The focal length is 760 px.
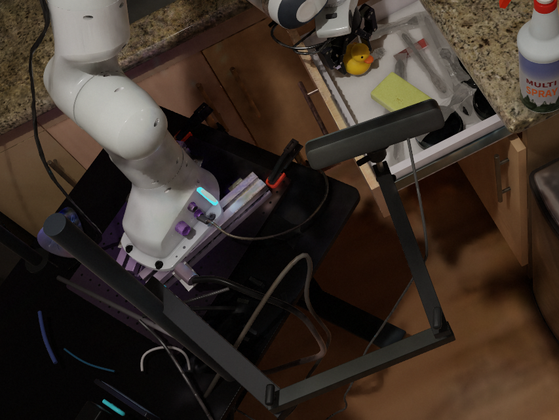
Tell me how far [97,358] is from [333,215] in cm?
52.9

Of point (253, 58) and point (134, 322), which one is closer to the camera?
point (134, 322)

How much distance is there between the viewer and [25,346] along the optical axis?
152.7cm

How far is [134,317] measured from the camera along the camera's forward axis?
1444 mm

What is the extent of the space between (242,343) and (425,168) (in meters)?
0.471

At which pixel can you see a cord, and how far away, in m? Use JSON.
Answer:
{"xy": [263, 238], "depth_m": 1.408}

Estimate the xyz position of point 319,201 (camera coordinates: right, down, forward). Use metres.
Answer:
(0.078, -0.017, 1.484)

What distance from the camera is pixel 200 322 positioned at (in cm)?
104.6

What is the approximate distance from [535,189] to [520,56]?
0.350 m

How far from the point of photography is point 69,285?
1523mm

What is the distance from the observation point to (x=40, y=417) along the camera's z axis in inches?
56.81

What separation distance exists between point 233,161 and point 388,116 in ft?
2.195

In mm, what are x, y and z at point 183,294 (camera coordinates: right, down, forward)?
(-183, 161, 1457)

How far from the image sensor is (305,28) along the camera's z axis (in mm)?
1800

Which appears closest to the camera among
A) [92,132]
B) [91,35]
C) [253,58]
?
[91,35]

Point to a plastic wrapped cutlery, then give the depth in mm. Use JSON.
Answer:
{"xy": [454, 67], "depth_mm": 1497}

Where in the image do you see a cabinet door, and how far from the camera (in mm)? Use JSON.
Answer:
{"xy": [497, 168], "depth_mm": 1561}

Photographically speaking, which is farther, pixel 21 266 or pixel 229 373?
pixel 21 266

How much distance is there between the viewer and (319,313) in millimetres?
2091

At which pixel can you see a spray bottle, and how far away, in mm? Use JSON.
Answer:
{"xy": [551, 53], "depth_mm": 1156}

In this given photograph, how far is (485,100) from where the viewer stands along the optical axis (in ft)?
4.861
